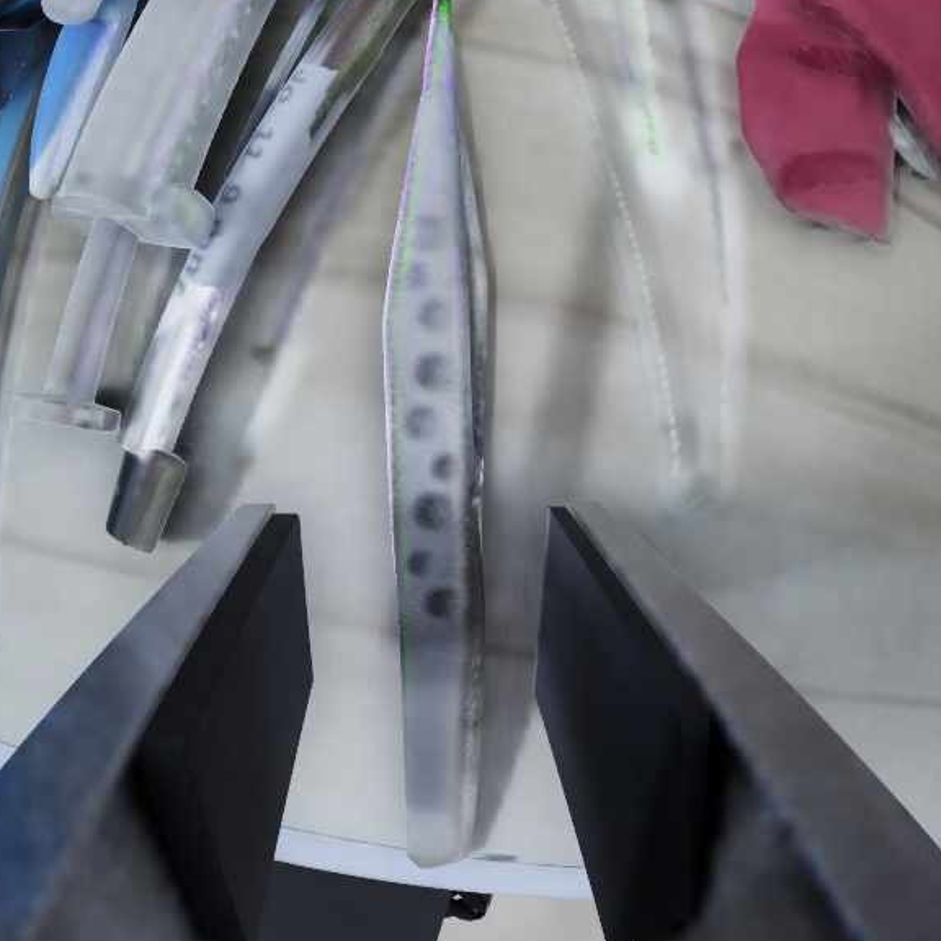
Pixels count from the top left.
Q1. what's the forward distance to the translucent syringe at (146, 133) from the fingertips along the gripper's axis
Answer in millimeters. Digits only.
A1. 10

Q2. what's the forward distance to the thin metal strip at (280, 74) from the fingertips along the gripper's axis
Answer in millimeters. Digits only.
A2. 28

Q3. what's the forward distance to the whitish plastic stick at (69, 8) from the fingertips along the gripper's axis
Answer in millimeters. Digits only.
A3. 17

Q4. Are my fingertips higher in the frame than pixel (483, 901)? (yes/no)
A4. Yes

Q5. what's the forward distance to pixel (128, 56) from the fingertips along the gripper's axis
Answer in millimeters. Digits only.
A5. 12

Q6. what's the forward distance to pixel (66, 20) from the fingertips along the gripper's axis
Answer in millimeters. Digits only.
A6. 19

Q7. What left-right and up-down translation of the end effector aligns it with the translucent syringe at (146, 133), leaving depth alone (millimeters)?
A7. 34 left, 59 up

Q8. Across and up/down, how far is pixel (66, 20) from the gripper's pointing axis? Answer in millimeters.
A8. 54 left, 85 up

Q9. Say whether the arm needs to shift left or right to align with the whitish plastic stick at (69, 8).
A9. left

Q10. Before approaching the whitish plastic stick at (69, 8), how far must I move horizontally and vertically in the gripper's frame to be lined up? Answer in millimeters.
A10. 52 left, 86 up

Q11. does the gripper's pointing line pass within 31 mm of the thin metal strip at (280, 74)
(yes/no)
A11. No

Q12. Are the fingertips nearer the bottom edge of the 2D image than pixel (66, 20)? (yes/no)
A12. Yes

